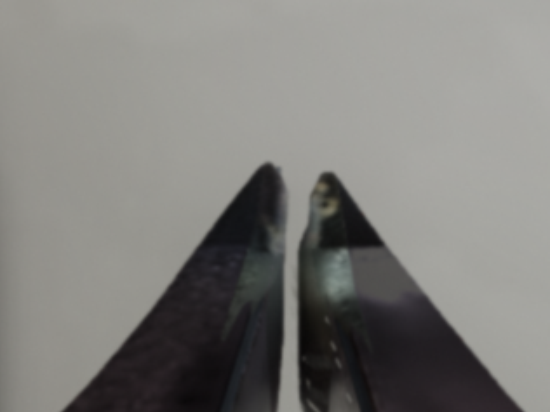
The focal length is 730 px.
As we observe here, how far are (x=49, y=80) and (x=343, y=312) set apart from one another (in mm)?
166

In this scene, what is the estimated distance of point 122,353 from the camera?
63 millimetres

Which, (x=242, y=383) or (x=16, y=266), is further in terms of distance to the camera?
(x=16, y=266)

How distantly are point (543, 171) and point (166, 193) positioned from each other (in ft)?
0.34

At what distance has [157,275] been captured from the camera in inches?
7.50

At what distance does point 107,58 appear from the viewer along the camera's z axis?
212 millimetres

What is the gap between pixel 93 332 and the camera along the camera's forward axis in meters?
0.19

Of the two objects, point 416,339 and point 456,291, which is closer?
point 416,339

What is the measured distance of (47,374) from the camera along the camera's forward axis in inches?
7.24

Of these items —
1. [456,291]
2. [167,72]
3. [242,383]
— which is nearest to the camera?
[242,383]

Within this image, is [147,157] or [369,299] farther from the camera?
[147,157]

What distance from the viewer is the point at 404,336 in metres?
0.06

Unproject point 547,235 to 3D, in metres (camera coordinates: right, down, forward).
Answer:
(0.071, 0.008, 0.188)

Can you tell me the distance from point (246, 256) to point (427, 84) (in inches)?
5.64

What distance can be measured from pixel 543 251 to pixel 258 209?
127 mm

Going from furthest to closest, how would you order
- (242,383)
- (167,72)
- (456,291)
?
(167,72) > (456,291) > (242,383)

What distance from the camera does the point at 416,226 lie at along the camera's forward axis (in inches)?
7.52

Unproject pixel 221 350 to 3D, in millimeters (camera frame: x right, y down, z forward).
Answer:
(-4, 12, 63)

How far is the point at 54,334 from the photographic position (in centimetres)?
18.7

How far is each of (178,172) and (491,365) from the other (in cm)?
9.5

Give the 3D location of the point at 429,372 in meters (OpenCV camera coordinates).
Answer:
(0.013, 0.014, 0.060)

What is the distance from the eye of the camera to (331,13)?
214 millimetres

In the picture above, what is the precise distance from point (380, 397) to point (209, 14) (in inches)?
6.90
